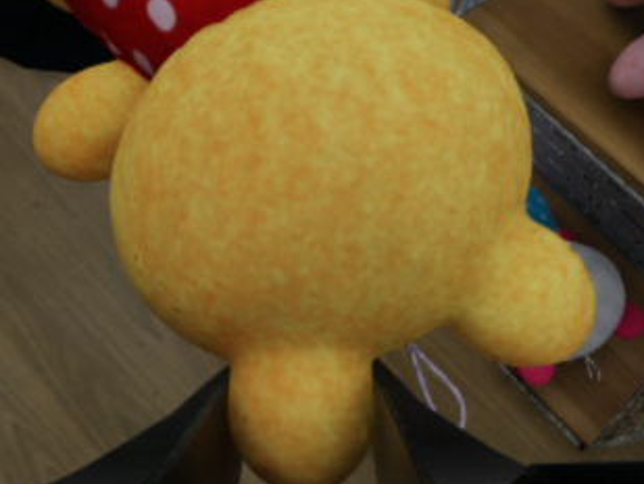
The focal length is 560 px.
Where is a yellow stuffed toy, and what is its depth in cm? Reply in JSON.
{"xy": [278, 205], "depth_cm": 10.9}
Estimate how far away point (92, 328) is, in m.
0.487
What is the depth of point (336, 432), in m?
0.122
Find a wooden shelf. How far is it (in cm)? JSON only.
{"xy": [547, 30], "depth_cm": 34.1}
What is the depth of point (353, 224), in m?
0.112
